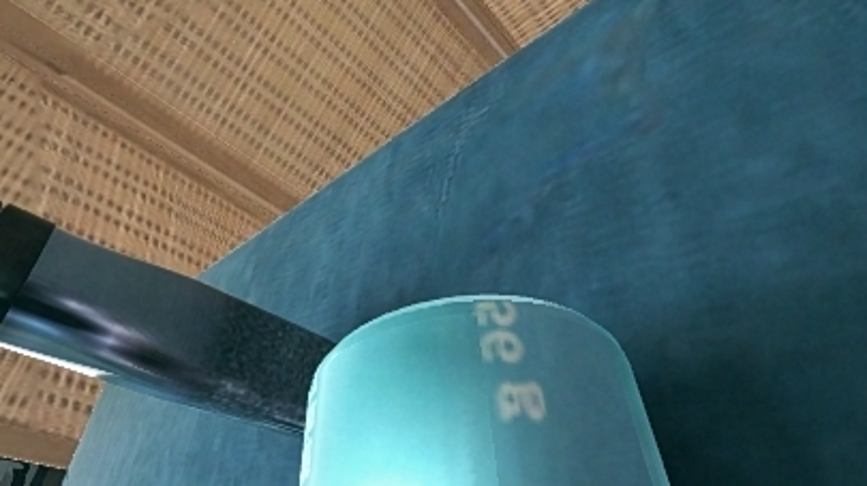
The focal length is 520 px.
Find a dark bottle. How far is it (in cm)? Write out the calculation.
Location: (138, 339)
Opposite edges: (145, 393), (187, 276)
Apparent span = sqrt((187 - 145)**2 + (393 - 276)**2) = 124 px
Physical span ~ 3.8 cm
Distance = focal length * physical span / apparent span = 520 * 3.8 / 124 = 15.9 cm
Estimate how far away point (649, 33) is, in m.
0.17
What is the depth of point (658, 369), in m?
0.12
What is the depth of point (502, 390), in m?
0.07
